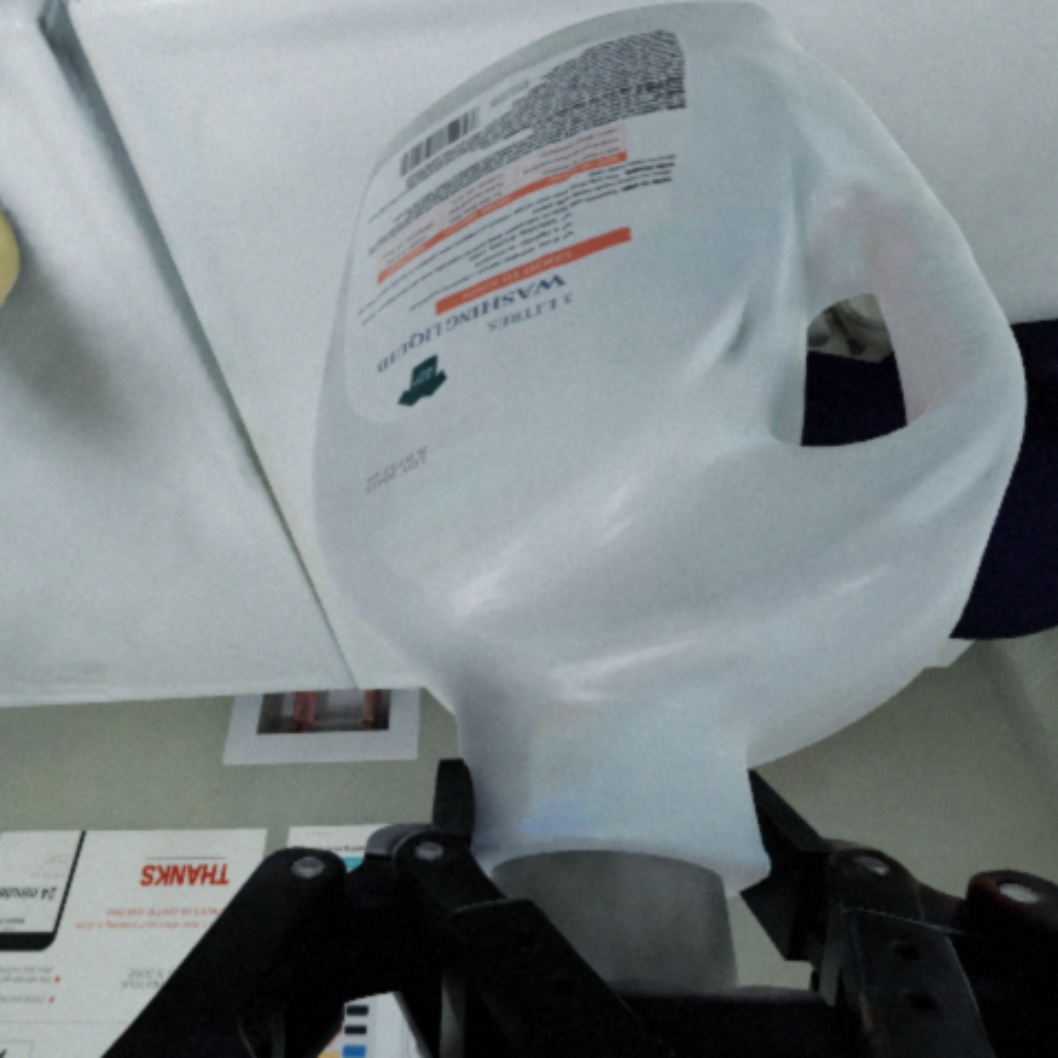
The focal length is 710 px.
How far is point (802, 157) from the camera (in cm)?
19.3
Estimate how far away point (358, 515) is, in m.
0.17
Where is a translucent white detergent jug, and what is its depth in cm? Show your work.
Pixel: (546, 350)
Opposite edges: (353, 614), (987, 284)
Size in the image = √((987 - 353)² + (614 - 284)²) = 715 px
Real size ≈ 16.1 cm
Distance = focal length · real size / size in the image = 710 · 16.1 / 715 = 16.0 cm
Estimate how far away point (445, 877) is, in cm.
10.5
